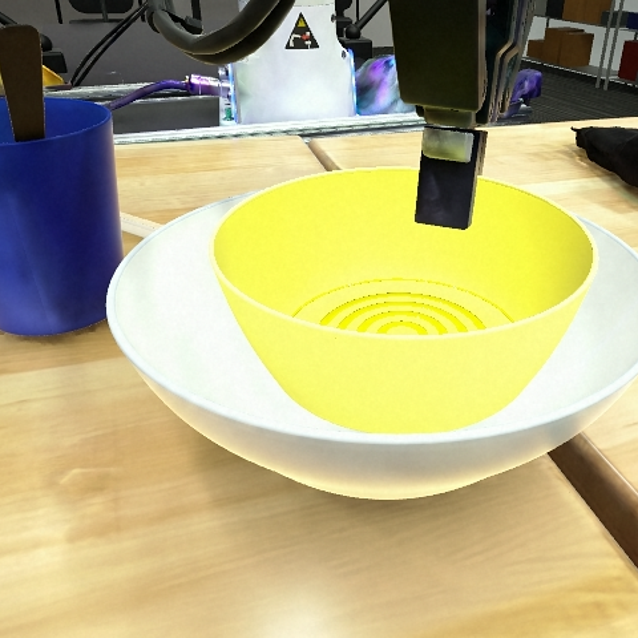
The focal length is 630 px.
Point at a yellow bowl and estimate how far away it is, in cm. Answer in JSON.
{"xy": [374, 347], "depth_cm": 15.3}
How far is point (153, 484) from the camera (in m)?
0.23
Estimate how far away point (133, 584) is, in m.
0.19
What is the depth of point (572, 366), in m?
0.22
